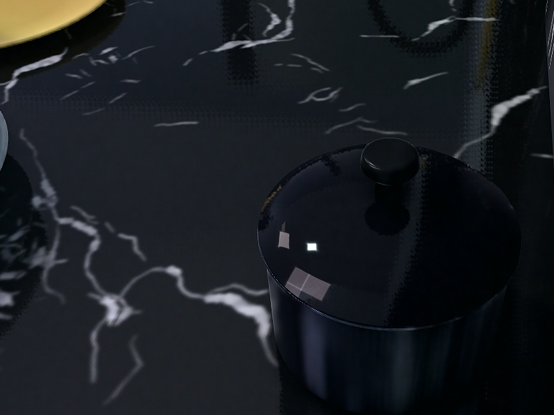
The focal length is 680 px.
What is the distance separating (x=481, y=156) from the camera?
432mm

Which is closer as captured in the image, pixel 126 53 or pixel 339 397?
pixel 339 397

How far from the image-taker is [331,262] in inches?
10.39

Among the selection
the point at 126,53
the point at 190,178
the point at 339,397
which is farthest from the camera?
the point at 126,53

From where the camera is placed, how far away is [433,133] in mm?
453

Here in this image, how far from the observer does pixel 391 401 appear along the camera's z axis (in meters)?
0.290

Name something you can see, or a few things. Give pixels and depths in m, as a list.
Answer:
- dark lidded pot (349, 348): 0.271 m
- pot lid (378, 247): 0.263 m

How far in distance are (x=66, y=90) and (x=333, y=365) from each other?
34.2 centimetres

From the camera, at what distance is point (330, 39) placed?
21.86 inches

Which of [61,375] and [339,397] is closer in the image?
[339,397]

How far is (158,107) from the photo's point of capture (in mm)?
498

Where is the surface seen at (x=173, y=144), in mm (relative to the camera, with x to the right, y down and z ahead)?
(-70, -43, 464)

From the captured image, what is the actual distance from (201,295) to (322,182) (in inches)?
4.25

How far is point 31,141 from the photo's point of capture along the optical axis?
478 millimetres

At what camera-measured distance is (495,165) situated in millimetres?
425

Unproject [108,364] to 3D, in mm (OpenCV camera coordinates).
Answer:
(-82, 77, 335)

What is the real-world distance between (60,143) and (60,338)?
17.2 cm

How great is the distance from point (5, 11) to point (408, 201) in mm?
494
